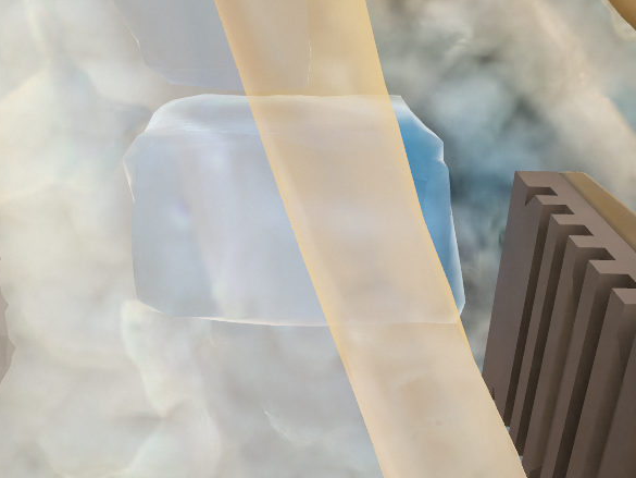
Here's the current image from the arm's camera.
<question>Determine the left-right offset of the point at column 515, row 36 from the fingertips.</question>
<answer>right: 3.1 cm</answer>
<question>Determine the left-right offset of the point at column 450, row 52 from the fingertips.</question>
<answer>right: 2.3 cm</answer>
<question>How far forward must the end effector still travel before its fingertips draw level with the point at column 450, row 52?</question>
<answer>2.4 cm</answer>
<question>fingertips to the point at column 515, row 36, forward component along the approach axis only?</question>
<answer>2.5 cm</answer>
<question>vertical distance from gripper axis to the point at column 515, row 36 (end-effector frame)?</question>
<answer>up: 2.0 cm</answer>
